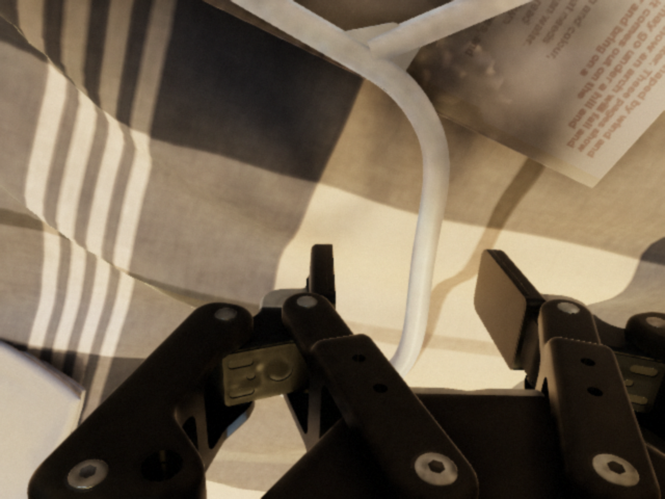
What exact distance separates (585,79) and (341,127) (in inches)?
3.01

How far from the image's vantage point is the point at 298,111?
0.18 metres

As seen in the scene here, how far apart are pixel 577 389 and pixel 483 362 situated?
19.3 cm

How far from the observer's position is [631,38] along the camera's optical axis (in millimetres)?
144

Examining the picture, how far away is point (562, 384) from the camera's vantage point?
0.296 ft

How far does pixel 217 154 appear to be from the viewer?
18.2 centimetres

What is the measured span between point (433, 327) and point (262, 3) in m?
0.18

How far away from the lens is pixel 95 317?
0.820 ft

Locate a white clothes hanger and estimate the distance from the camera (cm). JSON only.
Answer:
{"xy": [370, 52], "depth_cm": 12.6}

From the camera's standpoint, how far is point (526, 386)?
0.13 m

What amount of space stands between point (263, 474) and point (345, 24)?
11.98 inches

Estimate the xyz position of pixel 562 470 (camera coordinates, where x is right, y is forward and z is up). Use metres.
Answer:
(0.034, 0.076, -0.032)

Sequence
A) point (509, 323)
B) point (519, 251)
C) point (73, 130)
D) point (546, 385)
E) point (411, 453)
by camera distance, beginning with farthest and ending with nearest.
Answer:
point (519, 251)
point (73, 130)
point (509, 323)
point (546, 385)
point (411, 453)

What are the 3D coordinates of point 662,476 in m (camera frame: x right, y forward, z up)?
(0.051, 0.080, -0.035)

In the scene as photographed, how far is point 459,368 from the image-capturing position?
0.28m

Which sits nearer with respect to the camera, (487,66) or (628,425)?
(628,425)

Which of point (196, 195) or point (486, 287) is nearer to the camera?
point (486, 287)

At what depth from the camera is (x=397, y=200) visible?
0.644ft
